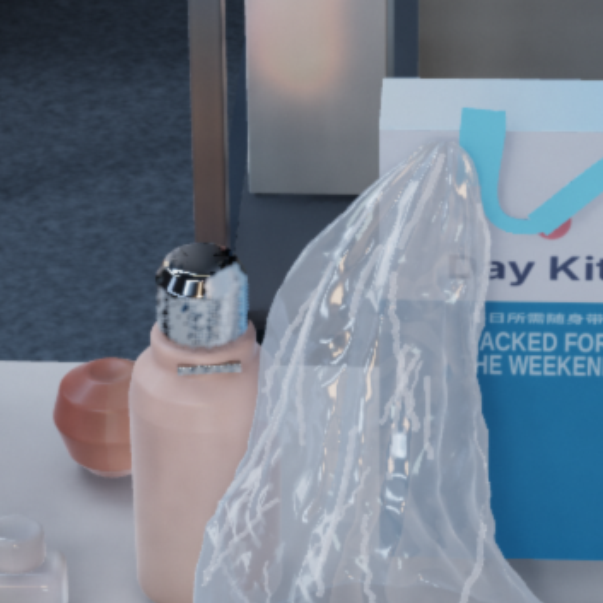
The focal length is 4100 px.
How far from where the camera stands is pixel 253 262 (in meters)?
2.90

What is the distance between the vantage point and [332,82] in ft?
9.63

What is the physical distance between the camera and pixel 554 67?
10.022 feet

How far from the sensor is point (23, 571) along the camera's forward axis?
2243 millimetres

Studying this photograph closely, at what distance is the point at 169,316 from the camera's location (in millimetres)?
2208

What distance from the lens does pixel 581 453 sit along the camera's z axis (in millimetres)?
2291

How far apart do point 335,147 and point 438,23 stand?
0.478ft

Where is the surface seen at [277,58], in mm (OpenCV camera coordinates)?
(-17, -173, 2929)

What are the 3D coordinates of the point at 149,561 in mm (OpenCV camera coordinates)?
(-85, 144, 2277)

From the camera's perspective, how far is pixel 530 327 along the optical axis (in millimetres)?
2253

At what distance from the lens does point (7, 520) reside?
2.25 m

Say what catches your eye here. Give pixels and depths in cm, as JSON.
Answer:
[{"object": "clear bag", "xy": [390, 586], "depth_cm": 216.2}, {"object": "small jar", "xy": [9, 564], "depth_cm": 224.0}]
